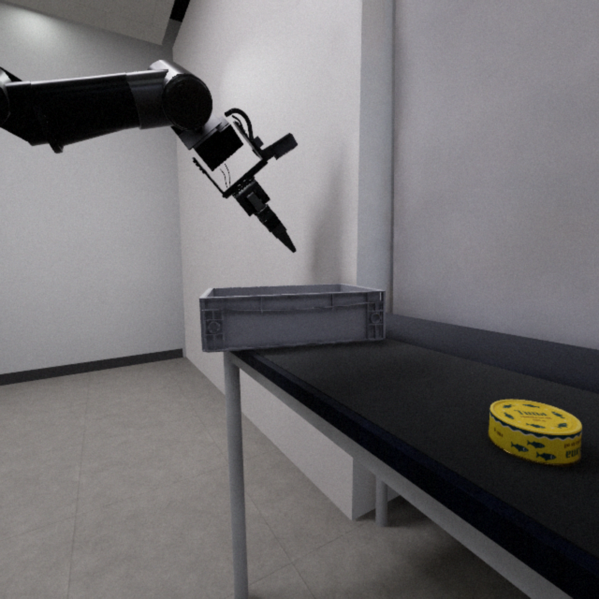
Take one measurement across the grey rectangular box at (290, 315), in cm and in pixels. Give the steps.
True size ≈ 38.9 cm
Endpoints: (200, 320), (385, 310)
Size in pixels = √((385 - 200)² + (320 - 310)²) = 185 px
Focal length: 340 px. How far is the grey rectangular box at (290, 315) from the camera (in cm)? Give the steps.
Distance = focal length · true size / size in pixels = 340 · 38.9 / 185 = 71.5 cm
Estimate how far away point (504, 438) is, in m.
0.311
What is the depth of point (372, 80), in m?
1.070
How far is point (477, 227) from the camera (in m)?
0.887
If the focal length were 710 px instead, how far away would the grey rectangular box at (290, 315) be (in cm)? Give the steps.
Distance = focal length · true size / size in pixels = 710 · 38.9 / 185 = 149.3 cm
